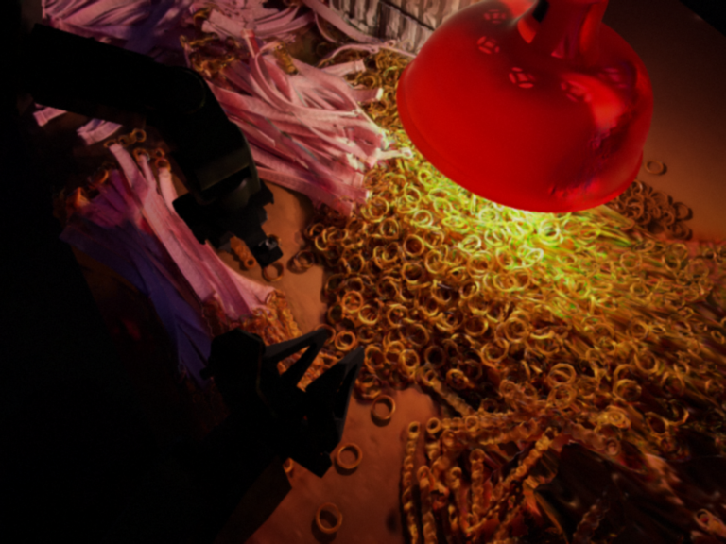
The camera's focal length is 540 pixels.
* **Euclidean the red lamp shade at 527,119–the pink strap at 364,159:** 0.301 metres
* **further back: the red lamp shade at 527,119 or the pink strap at 364,159:** the pink strap
* **lens-to-pixel 407,40 distance:** 0.857 metres
* **pixel 180,518 distance from pixel 390,115:** 0.621 metres
* **depth reading for pixel 179,93:** 0.513 metres
* **pixel 390,115 compared to pixel 467,249, nearer:** pixel 467,249
* **more distant: pixel 126,220 or pixel 180,518:** pixel 126,220
* **spatial distance pixel 126,220 to pixel 472,288:** 0.445 metres
